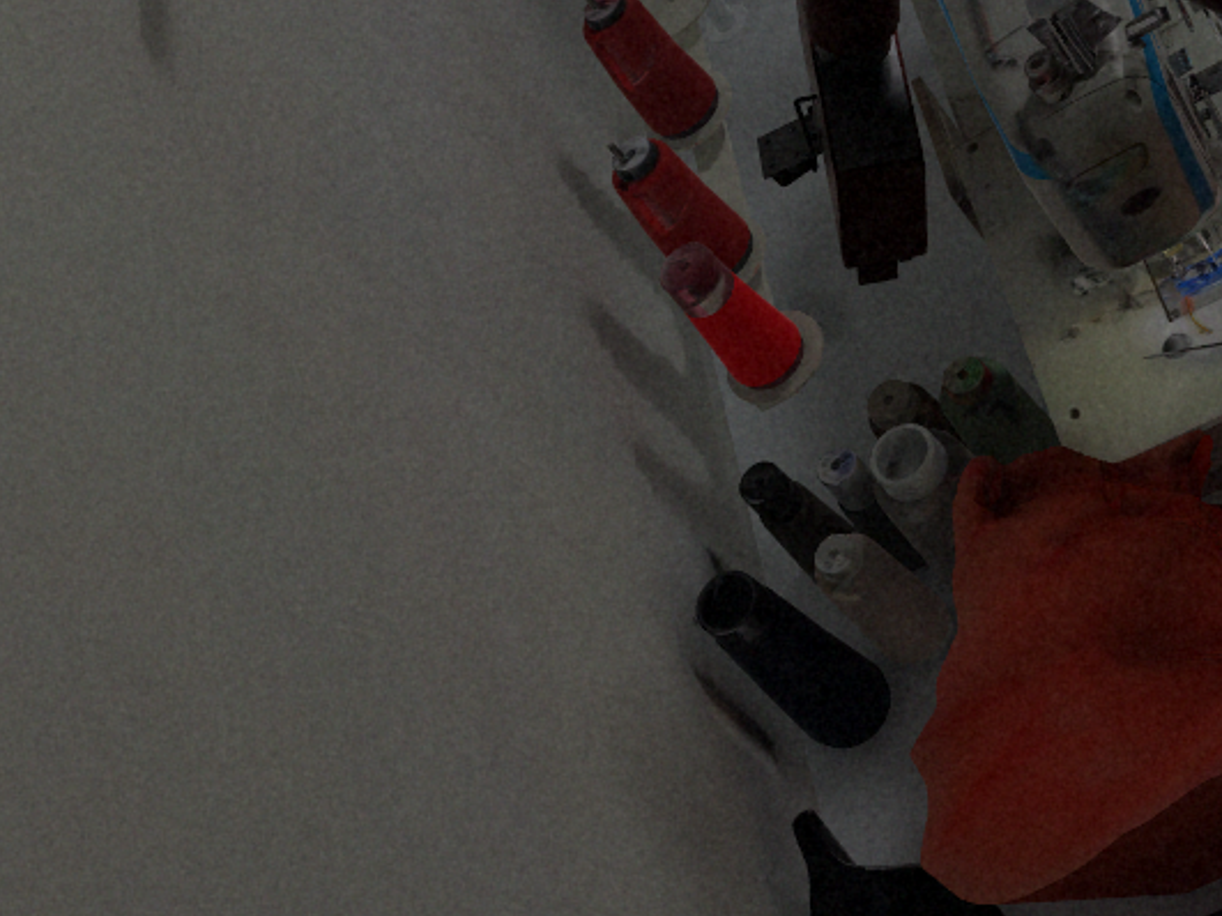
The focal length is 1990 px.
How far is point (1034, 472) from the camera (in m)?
1.192
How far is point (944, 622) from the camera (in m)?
1.317
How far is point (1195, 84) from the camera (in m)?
1.122
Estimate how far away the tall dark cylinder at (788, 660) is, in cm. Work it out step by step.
True span ≈ 5.4 cm
Edge pixels: (761, 688), (821, 628)
Span in pixels = sqrt((821 - 761)^2 + (688 - 628)^2) = 85 px
Depth = focal length * true span / span in pixels = 1990 * 5.4 / 85 = 126.4 cm
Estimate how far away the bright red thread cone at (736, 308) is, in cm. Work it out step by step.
True span ≈ 4.4 cm
Edge pixels: (705, 340), (754, 291)
Span in pixels = sqrt((754 - 705)^2 + (340 - 291)^2) = 69 px
Depth = focal length * true span / span in pixels = 1990 * 4.4 / 69 = 126.9 cm
